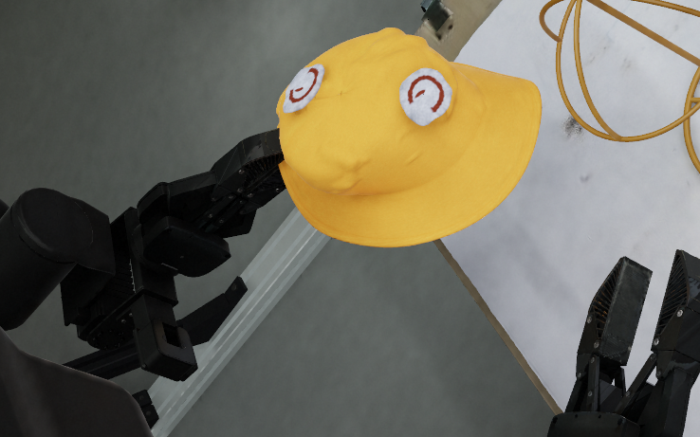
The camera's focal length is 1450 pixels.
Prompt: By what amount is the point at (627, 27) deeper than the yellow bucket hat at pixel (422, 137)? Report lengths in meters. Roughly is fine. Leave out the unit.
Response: 0.2

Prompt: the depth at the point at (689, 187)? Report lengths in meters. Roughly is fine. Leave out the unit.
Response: 1.2

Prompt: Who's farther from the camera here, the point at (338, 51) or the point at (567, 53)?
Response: point at (567, 53)

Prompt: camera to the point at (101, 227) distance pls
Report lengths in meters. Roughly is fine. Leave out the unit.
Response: 1.3

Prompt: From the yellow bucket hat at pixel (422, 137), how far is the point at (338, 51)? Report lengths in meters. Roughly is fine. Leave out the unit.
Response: 0.1

